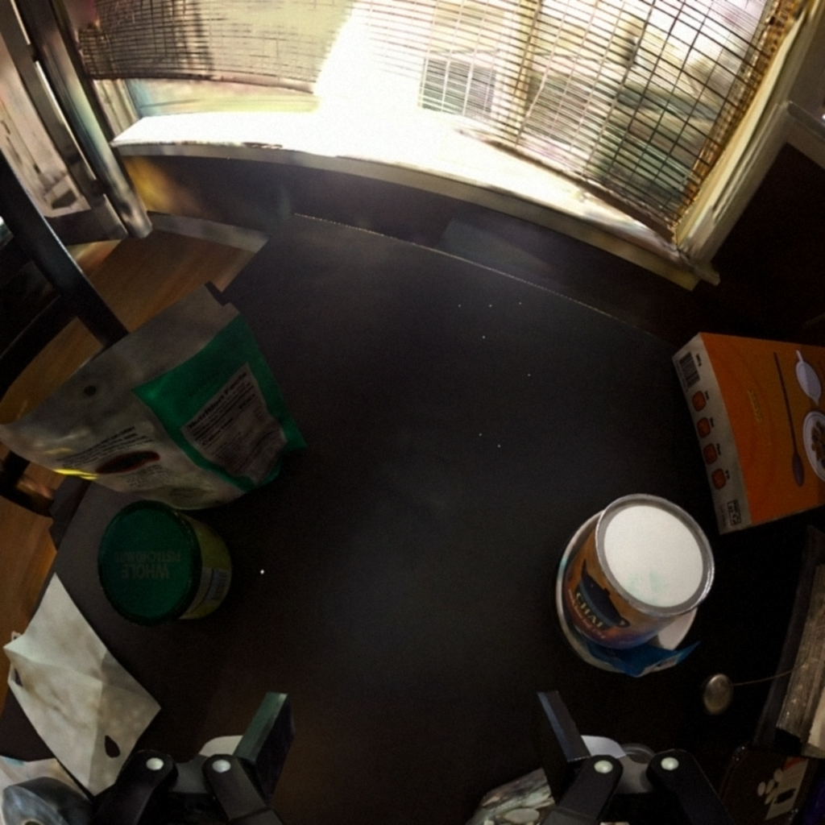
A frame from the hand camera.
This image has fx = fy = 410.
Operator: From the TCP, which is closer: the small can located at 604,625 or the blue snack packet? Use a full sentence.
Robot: When the small can located at 604,625 and the blue snack packet are compared by distance to the fingertips, the closer is the small can.
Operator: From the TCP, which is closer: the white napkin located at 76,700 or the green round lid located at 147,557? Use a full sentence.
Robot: When the white napkin located at 76,700 and the green round lid located at 147,557 are compared by distance to the fingertips, the closer is the green round lid.
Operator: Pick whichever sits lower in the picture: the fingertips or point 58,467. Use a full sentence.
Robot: The fingertips are lower in the picture.
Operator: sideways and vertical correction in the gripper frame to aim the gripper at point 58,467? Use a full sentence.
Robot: It's 19.2 cm left and 7.8 cm up in the gripper's frame.
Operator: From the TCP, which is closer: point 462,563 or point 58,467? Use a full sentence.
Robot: When point 462,563 and point 58,467 are compared by distance to the fingertips, the closer is point 462,563.
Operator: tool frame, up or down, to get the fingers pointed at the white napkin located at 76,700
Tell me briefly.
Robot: It's down in the gripper's frame.
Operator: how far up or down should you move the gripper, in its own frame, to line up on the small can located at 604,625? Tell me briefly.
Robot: Shift 1.9 cm down.
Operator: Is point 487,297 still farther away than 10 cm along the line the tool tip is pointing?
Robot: Yep.
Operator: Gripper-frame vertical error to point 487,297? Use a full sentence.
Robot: In the gripper's frame, point 487,297 sits relative to its pointing line, up or down, at 23.3 cm up.
